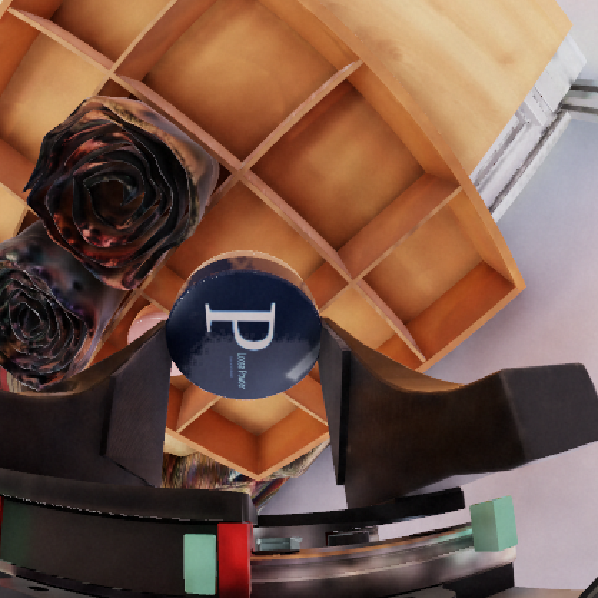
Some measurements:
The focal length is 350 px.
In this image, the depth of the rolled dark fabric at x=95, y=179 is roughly 13.2 cm.
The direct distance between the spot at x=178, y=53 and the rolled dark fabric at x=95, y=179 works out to 9.5 cm.
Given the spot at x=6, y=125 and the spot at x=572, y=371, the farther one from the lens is the spot at x=6, y=125.
